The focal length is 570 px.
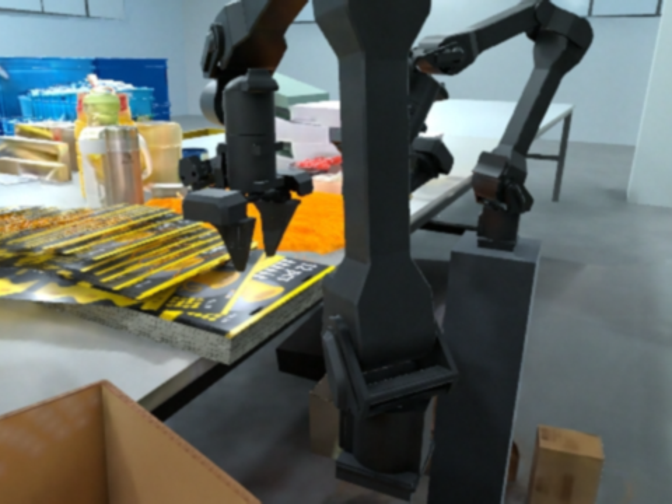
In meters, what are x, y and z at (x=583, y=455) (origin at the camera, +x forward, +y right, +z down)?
(1.360, 0.582, 0.480)

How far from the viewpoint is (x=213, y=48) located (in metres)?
0.587

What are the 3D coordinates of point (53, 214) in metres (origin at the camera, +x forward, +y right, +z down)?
(0.935, -0.475, -0.062)

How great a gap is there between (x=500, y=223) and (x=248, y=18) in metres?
0.605

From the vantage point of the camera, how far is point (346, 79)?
1.308 feet

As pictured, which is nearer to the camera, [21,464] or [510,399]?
[21,464]

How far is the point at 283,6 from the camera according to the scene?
0.510 meters

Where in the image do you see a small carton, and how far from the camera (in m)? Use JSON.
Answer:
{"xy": [557, 454], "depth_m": 1.377}

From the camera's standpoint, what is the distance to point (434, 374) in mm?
424

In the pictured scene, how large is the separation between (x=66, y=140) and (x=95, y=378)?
1195mm

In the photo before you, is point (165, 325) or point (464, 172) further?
point (464, 172)

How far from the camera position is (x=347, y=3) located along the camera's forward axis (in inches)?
14.16

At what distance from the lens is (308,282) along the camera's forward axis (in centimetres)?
72.5

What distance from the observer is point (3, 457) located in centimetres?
32.8

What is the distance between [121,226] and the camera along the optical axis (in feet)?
2.540

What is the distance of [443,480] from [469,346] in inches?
12.08

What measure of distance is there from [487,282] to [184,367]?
0.580 meters

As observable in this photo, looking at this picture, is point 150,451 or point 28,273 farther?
point 28,273
